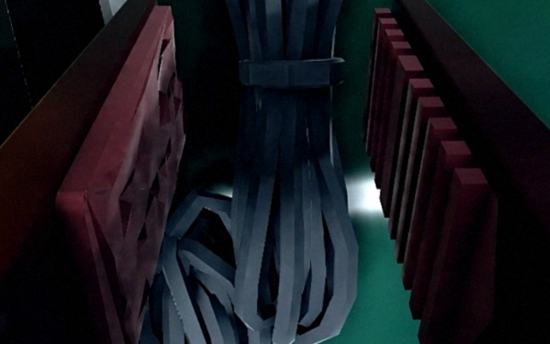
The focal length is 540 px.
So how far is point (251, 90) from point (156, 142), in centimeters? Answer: 2.8cm
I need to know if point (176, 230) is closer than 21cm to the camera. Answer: Yes
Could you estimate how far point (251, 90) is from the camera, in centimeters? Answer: 8.6cm
